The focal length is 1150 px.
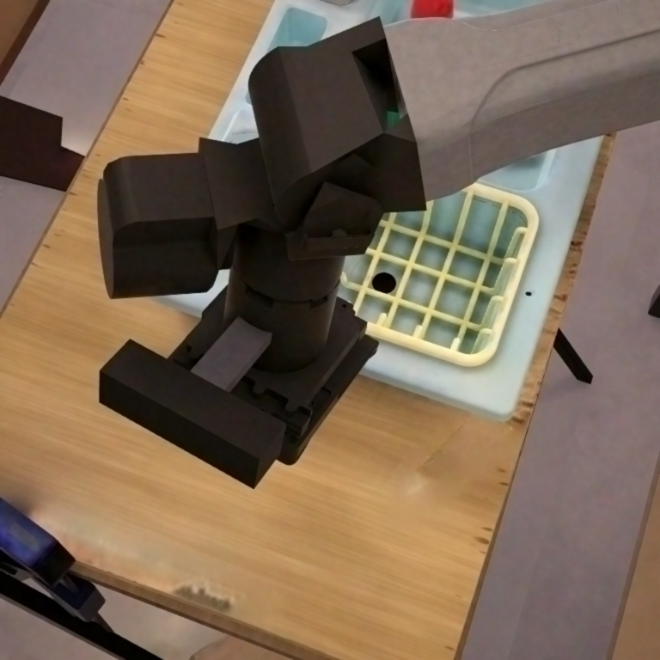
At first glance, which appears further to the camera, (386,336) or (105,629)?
(105,629)

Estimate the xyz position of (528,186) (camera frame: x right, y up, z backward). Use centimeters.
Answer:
(15.0, 10.8, -86.8)

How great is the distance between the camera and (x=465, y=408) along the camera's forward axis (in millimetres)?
740

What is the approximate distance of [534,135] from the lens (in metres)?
0.49

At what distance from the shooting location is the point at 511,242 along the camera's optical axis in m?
0.80

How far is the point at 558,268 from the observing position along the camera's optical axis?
2.541 ft

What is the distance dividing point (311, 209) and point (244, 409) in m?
0.12

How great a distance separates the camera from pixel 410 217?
0.84 m

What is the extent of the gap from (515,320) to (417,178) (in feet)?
0.95

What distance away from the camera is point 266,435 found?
0.54 metres

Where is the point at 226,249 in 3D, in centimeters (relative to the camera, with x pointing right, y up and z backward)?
(-4.7, 3.7, -52.6)

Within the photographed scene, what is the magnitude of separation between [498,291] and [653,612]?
0.25 m

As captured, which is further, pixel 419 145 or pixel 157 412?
pixel 157 412

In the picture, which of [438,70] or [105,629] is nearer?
[438,70]

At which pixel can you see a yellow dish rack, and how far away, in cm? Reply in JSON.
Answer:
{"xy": [454, 352], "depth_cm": 73.8}

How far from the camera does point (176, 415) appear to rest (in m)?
0.54

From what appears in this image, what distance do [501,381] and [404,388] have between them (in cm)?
6.3

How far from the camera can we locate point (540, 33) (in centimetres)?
47.4
